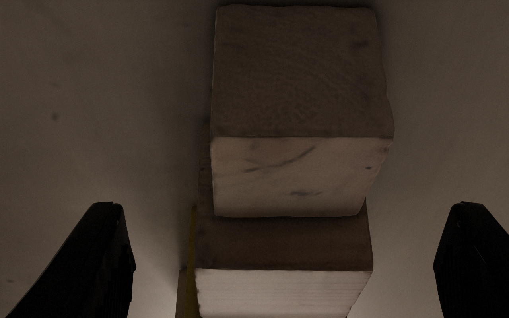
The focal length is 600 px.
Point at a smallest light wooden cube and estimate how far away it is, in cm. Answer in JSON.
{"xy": [328, 109], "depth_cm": 13.0}
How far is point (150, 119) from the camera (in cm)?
19.1
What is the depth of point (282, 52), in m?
0.138
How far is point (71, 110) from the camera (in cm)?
18.7
